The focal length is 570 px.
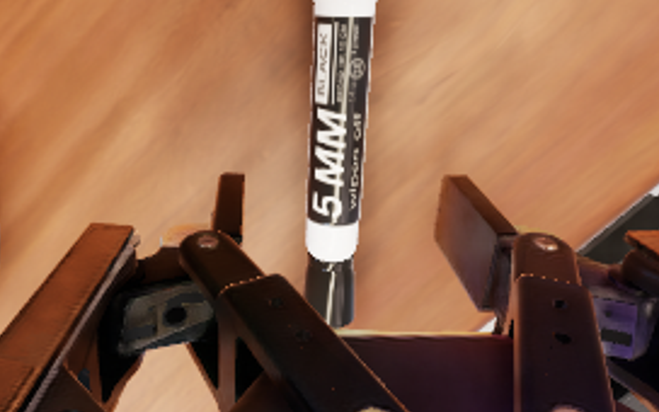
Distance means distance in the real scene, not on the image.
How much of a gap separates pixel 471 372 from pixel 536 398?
1.4 cm

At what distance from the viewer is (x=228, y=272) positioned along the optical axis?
11.0 cm

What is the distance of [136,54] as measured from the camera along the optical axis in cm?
16.9

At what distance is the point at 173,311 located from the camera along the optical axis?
116 millimetres

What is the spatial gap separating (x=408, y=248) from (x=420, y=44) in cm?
7.0

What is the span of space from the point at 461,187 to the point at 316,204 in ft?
0.14

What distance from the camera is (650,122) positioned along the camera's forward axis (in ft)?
0.66

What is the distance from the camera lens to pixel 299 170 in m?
0.19

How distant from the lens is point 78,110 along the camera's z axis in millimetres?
172

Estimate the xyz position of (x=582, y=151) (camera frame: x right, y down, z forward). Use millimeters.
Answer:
(82, -19, 202)

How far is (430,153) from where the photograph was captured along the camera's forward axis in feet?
0.64

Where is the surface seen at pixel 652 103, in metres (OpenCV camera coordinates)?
(0.103, -0.034, 0.199)

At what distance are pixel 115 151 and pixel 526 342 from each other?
0.14m

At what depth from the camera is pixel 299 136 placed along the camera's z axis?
0.610 ft

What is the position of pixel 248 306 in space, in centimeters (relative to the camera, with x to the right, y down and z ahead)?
(-1.4, 1.7, 9.5)

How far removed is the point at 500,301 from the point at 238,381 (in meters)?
0.07

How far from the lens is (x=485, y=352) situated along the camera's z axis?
0.332 ft

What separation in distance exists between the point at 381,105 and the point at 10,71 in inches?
4.66
